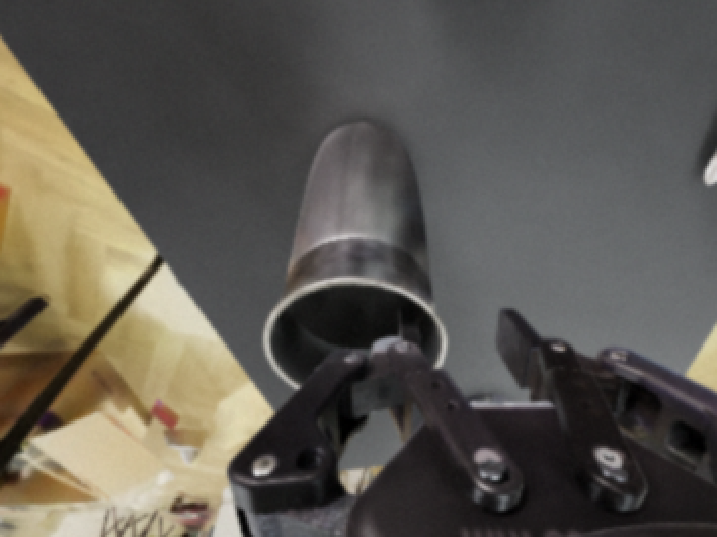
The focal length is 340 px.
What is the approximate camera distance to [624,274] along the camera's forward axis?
39.4cm

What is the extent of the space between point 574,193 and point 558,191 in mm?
18

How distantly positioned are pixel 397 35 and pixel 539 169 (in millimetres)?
173

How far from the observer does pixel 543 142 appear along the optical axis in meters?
0.32

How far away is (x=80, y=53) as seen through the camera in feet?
1.02

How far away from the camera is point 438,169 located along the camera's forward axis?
340 millimetres

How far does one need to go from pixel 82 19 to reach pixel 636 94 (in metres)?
0.44

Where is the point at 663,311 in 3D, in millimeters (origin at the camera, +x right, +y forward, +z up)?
(417, 422, -60)

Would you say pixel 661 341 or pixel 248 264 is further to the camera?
pixel 661 341

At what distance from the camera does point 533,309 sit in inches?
16.88

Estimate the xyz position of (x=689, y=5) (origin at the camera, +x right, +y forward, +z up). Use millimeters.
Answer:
(253, 263, 195)

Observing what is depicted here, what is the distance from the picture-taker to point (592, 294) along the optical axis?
412mm

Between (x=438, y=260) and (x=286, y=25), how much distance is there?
0.815ft

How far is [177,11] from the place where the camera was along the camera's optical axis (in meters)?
0.29

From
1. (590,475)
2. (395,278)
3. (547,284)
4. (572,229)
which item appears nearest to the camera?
(590,475)

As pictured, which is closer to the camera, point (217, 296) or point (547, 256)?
point (547, 256)

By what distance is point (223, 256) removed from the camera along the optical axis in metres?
0.41

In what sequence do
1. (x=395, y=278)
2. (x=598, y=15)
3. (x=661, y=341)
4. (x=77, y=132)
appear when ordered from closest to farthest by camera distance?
(x=395, y=278)
(x=598, y=15)
(x=77, y=132)
(x=661, y=341)

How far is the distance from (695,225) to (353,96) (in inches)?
15.48

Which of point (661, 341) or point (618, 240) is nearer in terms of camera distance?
point (618, 240)

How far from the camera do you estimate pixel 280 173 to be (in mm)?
351

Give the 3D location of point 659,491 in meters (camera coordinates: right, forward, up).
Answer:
(0.063, 0.059, -0.046)

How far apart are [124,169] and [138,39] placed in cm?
11.0
